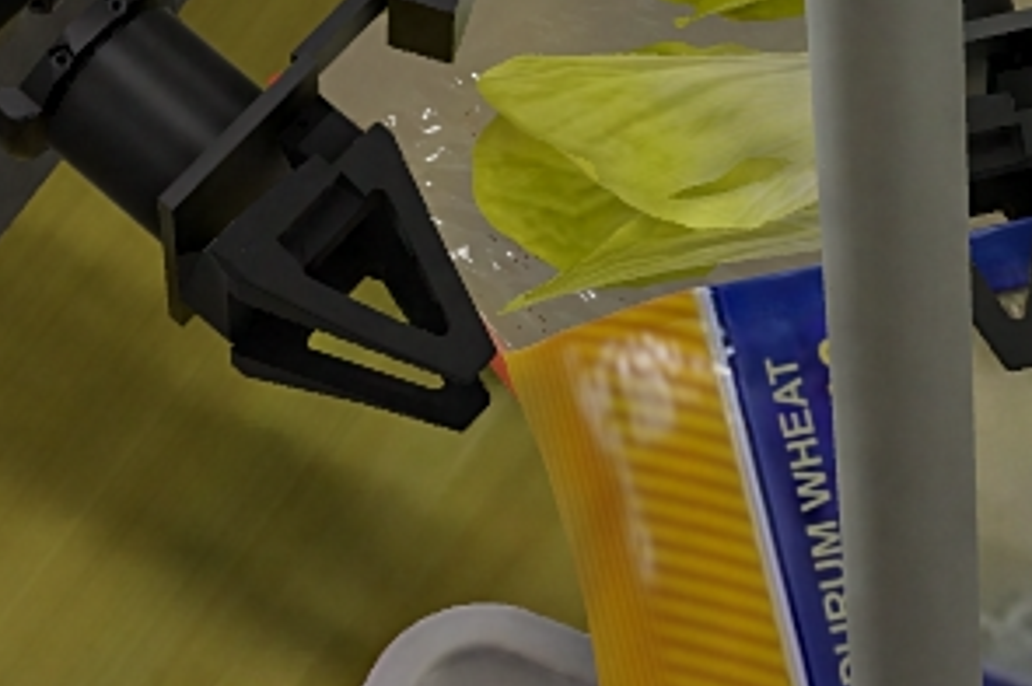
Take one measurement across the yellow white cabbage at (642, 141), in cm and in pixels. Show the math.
Real span ≈ 8.3 cm
Endpoints: (633, 49), (656, 282)
Apparent span = √((656 - 633)² + (282 - 49)²) = 234 px
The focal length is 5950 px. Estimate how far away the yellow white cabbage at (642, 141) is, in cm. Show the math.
Distance from the camera = focal length × real span / apparent span = 5950 × 8.3 / 234 = 211.0 cm
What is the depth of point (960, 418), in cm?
91.1
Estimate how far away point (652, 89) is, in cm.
200.8
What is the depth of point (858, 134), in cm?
84.1
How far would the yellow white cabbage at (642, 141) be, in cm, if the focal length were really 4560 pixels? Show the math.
Distance from the camera = focal length × real span / apparent span = 4560 × 8.3 / 234 = 161.7 cm
